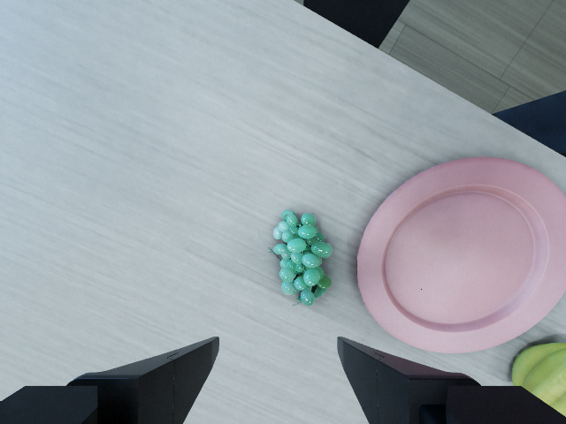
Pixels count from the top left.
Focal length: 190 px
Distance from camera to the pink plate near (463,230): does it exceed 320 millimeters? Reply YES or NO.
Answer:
NO
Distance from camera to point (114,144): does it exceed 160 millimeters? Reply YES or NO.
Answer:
YES
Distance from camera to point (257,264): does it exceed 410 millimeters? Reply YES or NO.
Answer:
NO
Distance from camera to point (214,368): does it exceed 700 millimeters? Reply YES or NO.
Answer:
NO
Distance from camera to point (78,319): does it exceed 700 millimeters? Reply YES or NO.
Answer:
NO
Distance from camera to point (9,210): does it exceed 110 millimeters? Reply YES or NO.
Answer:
YES
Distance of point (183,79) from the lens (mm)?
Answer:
219 millimeters
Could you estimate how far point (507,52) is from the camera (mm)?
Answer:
757 millimeters
